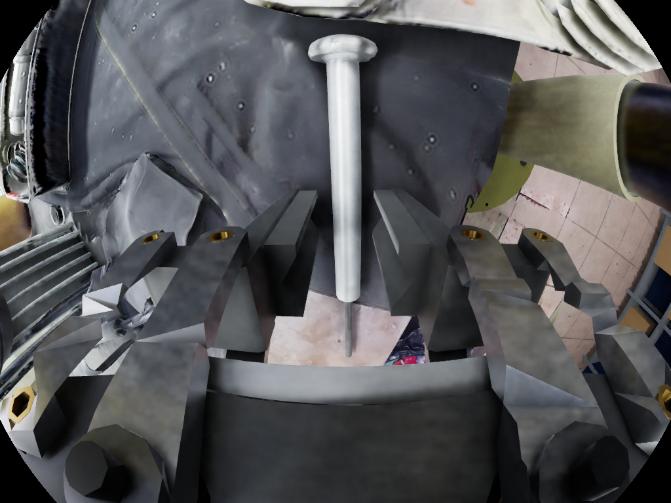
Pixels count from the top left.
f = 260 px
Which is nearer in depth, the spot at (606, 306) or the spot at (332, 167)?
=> spot at (606, 306)
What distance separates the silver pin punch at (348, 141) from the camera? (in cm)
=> 8.9
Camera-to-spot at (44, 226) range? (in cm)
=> 12.7
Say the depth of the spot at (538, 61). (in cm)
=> 76.1
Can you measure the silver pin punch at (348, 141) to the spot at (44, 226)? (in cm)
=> 27.7
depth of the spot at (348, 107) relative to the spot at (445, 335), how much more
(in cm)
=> 2.9
